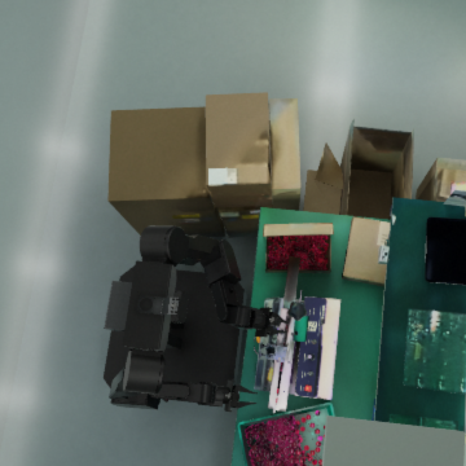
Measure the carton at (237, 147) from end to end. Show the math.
Real size ≈ 50.1 cm
Edges: (236, 93), (239, 206)
Size in pixels = √((239 − 236)² + (206 − 93)²) = 113 px
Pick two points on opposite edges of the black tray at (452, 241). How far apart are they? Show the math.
Real size ≈ 23.0 cm
Edges: (449, 219), (449, 283)
Size in pixels = 283 − 219 = 64 px
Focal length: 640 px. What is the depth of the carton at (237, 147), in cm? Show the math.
Depth = focal length × real size / size in pixels = 640 × 50.1 / 113 = 283.8 cm
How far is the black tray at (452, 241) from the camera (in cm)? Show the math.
Depth = focal length × real size / size in pixels = 640 × 23.0 / 64 = 230.0 cm
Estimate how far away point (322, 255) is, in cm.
258.9
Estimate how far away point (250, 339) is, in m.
2.527
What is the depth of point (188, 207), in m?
2.839
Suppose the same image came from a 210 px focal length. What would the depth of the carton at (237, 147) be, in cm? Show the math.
Depth = focal length × real size / size in pixels = 210 × 50.1 / 113 = 93.1 cm
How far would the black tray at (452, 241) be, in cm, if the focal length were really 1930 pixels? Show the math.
Depth = focal length × real size / size in pixels = 1930 × 23.0 / 64 = 693.6 cm
